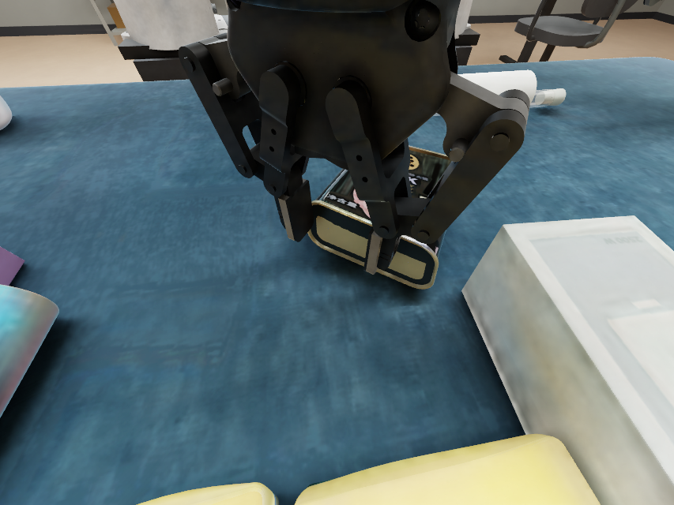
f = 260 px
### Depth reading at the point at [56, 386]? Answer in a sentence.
The distance from the camera to the point at [56, 386] is 15.4 centimetres.

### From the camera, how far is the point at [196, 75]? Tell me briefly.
The point at [196, 75] sits 11.5 centimetres from the camera.

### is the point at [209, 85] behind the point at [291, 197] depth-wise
No.

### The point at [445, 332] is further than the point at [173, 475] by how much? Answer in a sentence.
Behind the point at [173, 475], at a greater camera distance, sits the point at [445, 332], by 3.9 centimetres.

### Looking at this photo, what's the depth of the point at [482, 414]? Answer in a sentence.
The point at [482, 414] lies at roughly 13.9 centimetres from the camera.

